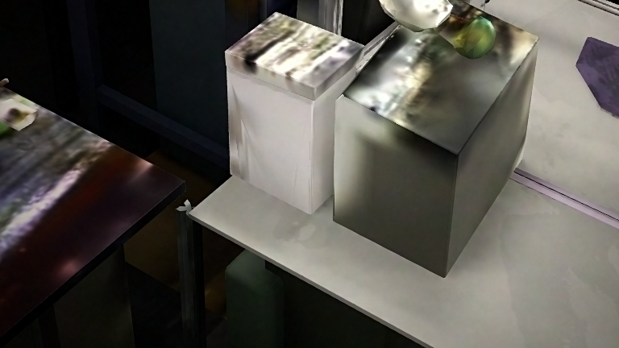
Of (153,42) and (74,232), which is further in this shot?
(153,42)

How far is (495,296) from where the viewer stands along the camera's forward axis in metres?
2.36

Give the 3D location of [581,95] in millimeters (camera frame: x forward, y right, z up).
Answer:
(2819, 610, 176)

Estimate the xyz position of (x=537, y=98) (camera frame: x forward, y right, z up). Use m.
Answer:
(2.807, 0.508, 0.168)

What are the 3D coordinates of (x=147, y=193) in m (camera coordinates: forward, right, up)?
(2.394, -0.309, -0.038)

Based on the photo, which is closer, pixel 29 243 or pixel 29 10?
pixel 29 243

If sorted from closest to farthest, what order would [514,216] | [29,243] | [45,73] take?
[29,243] → [514,216] → [45,73]

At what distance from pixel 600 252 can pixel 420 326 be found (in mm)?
413

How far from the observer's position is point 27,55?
13.560 ft

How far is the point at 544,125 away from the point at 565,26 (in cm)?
38.8

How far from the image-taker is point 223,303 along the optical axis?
10.944 feet

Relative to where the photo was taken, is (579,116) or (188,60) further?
(188,60)

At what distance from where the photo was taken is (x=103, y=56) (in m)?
4.13

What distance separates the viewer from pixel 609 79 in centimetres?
285.4

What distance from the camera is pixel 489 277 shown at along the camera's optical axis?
94.32 inches

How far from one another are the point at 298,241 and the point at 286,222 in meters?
0.06

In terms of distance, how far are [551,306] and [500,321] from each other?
10.7 cm

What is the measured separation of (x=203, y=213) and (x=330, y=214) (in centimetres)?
25.4

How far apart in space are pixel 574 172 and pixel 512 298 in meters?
0.40

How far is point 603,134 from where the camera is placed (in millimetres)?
2719

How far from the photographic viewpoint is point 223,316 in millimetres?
3300

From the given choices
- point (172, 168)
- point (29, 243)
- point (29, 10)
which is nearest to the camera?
point (29, 243)

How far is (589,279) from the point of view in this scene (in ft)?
7.87
